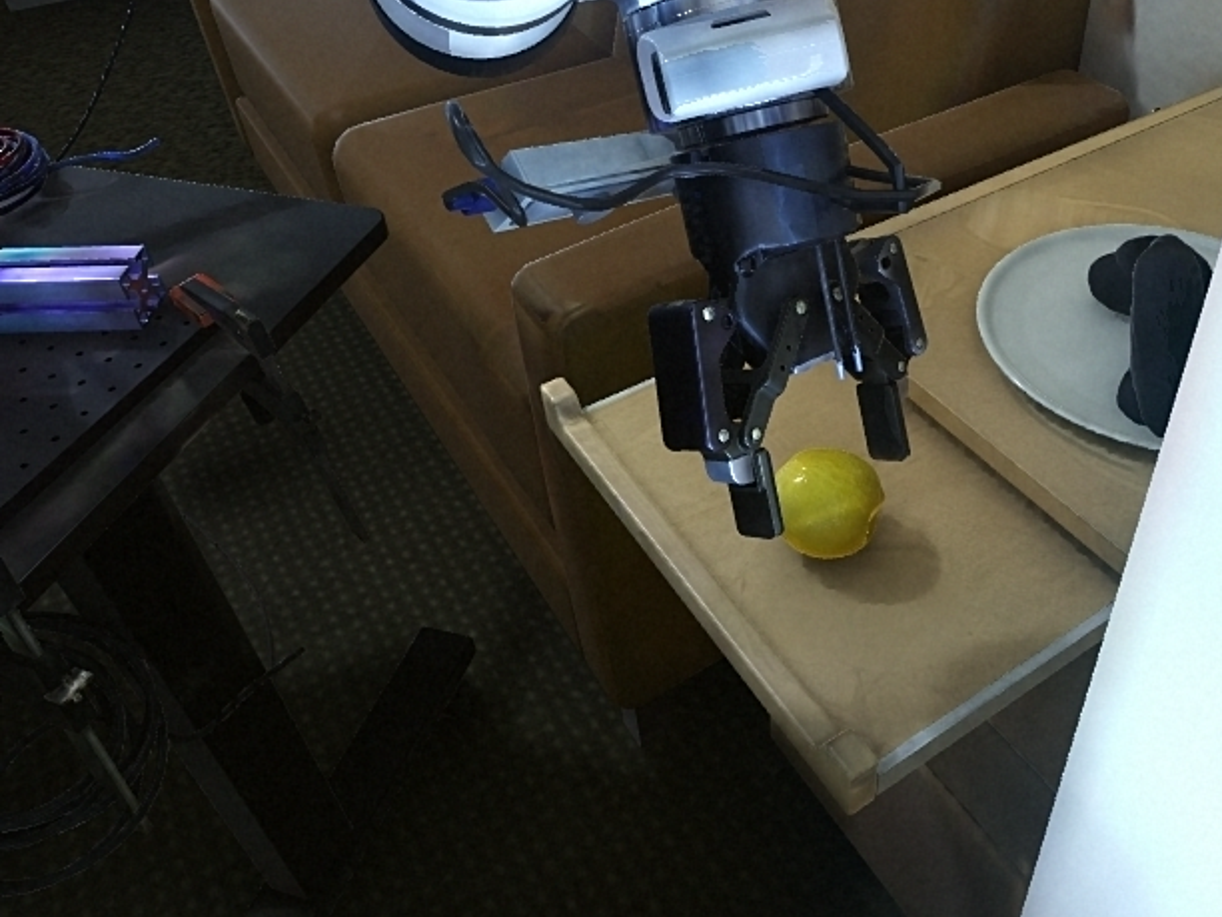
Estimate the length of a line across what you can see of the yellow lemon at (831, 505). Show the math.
Real span ≈ 6.7 cm
Opposite edges: (825, 448), (837, 557)
Span in pixels = sqrt((837 - 825)^2 + (557 - 448)^2) = 110 px
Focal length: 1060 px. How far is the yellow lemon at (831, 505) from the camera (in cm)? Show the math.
Depth = focal length * real span / span in pixels = 1060 * 6.7 / 110 = 64.6 cm
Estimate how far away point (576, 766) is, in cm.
132.5
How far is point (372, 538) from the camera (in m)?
1.62
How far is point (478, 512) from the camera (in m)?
1.65
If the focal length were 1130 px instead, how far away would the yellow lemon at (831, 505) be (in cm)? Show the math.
Depth = focal length * real span / span in pixels = 1130 * 6.7 / 110 = 68.8 cm
